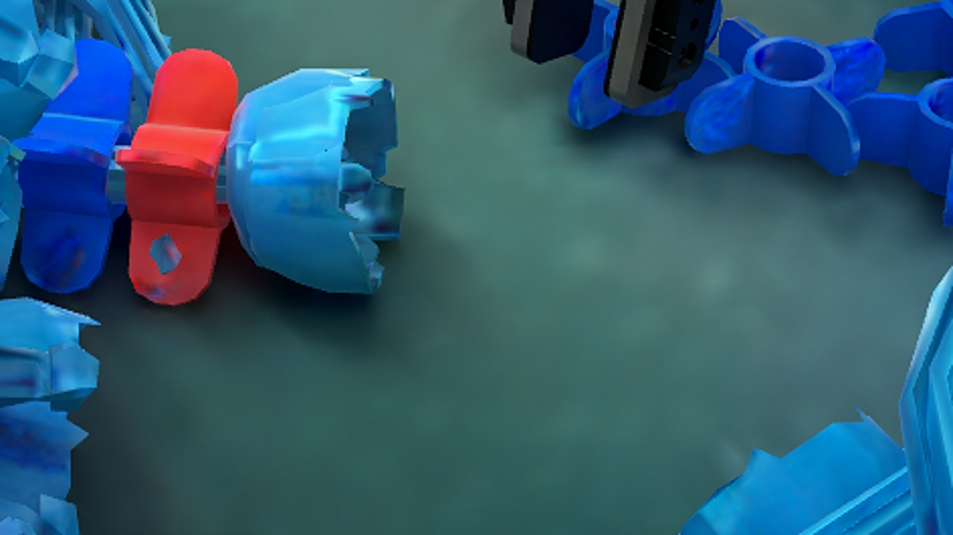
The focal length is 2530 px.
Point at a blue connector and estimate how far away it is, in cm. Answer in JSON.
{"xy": [802, 108], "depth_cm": 59.7}
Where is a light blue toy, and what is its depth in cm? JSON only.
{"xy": [295, 194], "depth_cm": 52.9}
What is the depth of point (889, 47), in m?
0.63
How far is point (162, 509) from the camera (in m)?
0.50
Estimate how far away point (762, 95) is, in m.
0.60
